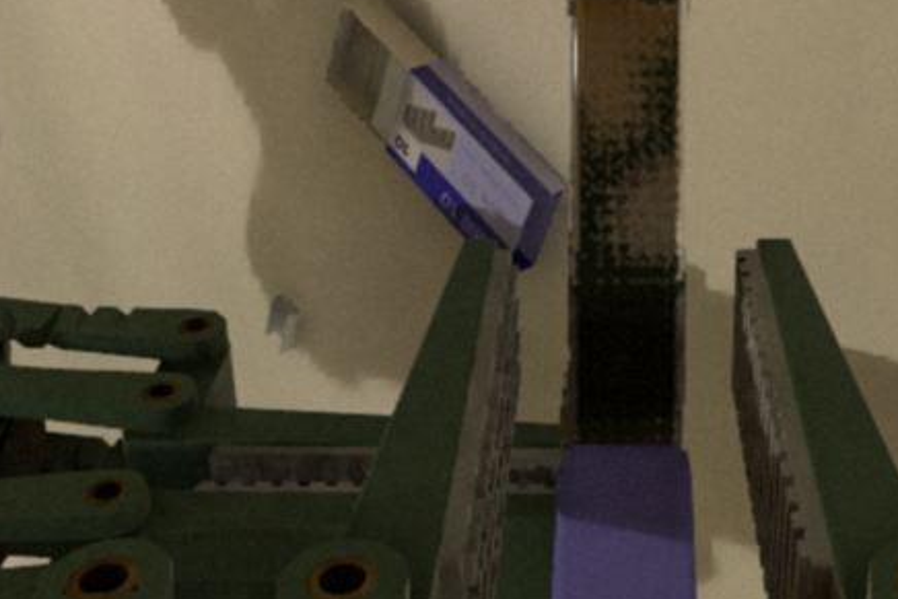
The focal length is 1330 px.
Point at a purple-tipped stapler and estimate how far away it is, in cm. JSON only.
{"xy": [639, 153], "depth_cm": 16.7}
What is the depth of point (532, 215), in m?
0.331
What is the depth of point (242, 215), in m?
0.447
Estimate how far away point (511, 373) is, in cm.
17.8
